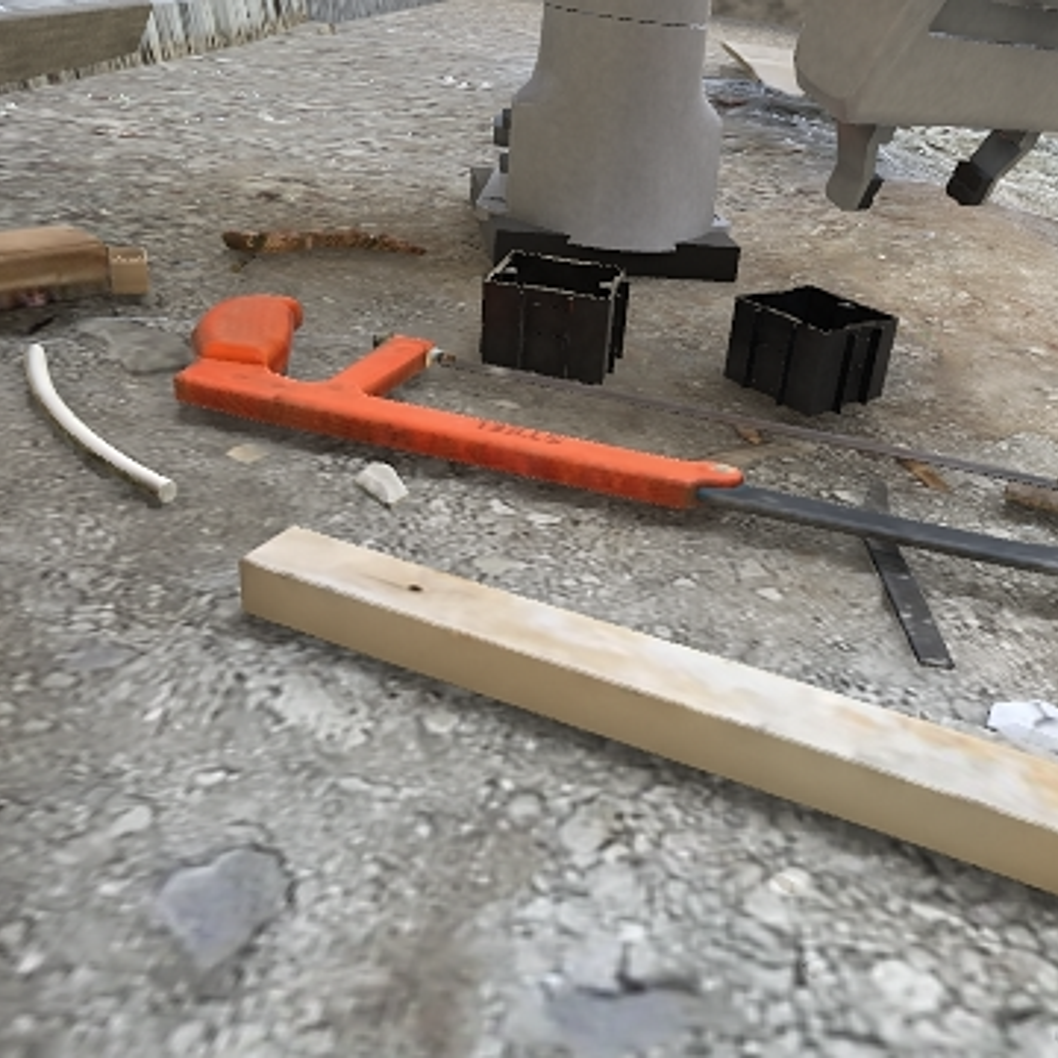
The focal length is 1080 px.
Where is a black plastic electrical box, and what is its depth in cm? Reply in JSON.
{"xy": [792, 327], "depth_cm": 55.1}
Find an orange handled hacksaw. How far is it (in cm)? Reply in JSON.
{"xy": [254, 345], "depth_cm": 48.9}
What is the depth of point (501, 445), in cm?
44.1
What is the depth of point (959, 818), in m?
0.280
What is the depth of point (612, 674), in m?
0.305
